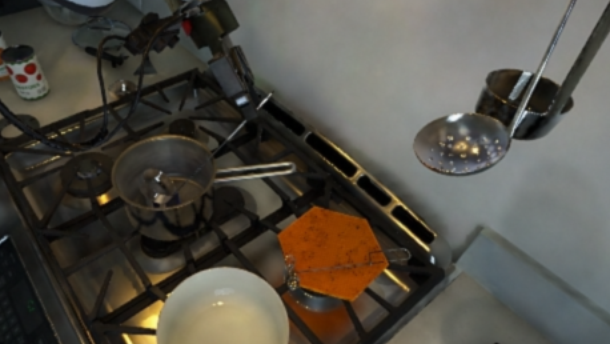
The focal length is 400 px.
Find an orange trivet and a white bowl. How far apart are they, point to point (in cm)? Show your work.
Orange trivet: pixel (328, 248), depth ≈ 69.5 cm
White bowl: pixel (245, 322), depth ≈ 60.7 cm
Difference across the image ≈ 17.4 cm
Depth difference = 69.5 - 60.7 = 8.8 cm
Straight-line distance = sqrt(difference across the image^2 + depth difference^2) = sqrt(17.4^2 + 8.8^2) = 19.5 cm
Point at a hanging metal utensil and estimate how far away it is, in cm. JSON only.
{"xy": [552, 110], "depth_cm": 34.6}
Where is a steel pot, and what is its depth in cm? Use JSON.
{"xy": [161, 151], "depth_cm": 73.9}
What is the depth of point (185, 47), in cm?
120.0
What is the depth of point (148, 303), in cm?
65.4
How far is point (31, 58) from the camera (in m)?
0.951
